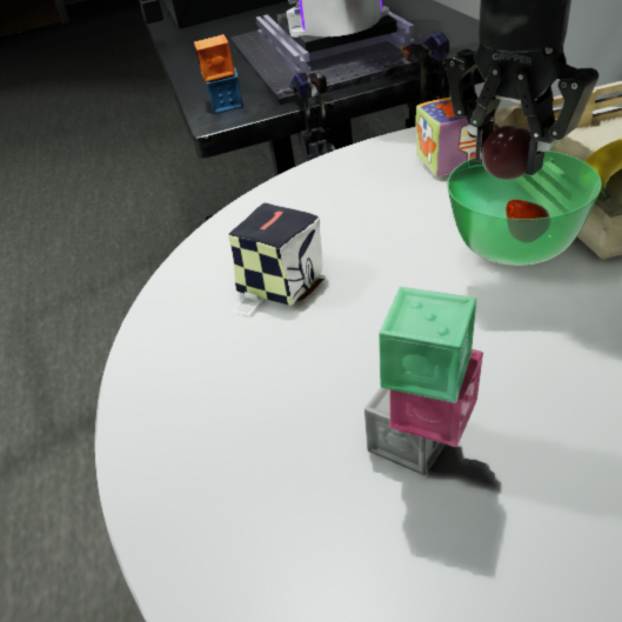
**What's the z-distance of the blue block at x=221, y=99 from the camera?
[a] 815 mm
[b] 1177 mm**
[b] 1177 mm

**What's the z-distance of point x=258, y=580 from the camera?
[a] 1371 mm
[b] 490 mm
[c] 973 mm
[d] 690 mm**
[b] 490 mm

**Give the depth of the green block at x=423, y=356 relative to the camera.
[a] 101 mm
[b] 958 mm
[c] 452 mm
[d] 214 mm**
[c] 452 mm

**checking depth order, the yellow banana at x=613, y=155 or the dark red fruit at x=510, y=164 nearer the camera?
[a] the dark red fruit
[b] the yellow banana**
[a] the dark red fruit

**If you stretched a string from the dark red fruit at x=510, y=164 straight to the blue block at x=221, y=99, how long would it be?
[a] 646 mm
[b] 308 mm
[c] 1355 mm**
[a] 646 mm

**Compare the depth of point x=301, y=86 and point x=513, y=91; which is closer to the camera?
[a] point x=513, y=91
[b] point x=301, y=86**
[a] point x=513, y=91

